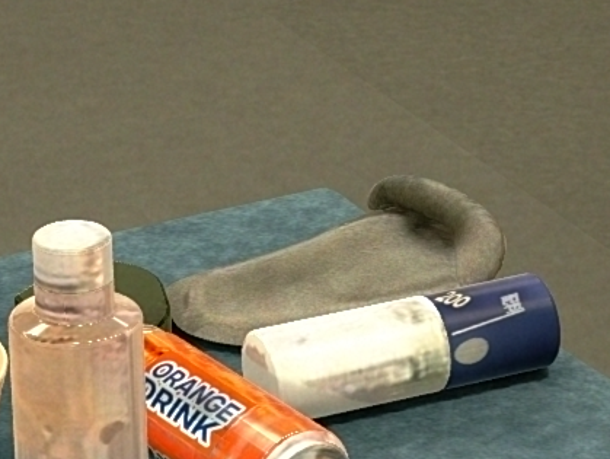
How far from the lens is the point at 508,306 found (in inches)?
70.94

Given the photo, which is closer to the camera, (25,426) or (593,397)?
(25,426)

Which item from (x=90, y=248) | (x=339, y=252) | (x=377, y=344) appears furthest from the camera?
(x=339, y=252)

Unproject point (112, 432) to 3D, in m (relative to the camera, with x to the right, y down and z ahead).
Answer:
(-0.080, 0.084, 1.537)

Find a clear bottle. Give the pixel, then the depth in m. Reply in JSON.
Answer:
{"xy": [50, 348], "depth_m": 1.518}

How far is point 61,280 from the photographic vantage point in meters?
1.517

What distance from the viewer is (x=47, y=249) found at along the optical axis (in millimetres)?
1515

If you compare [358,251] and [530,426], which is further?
[358,251]

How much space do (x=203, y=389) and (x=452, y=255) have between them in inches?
10.24

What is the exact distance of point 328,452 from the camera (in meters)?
1.662

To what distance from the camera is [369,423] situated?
1784 mm

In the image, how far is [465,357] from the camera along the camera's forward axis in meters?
1.791

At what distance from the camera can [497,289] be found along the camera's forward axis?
1.809 m

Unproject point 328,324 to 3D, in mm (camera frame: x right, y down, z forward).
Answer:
(11, 46, 1776)

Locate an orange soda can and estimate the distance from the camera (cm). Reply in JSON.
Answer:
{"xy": [240, 439], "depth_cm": 166.2}

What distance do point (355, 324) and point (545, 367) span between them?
115 mm

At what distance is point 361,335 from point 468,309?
5.8 centimetres

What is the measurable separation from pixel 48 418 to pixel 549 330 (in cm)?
35.7

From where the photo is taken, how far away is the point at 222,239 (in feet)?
6.516
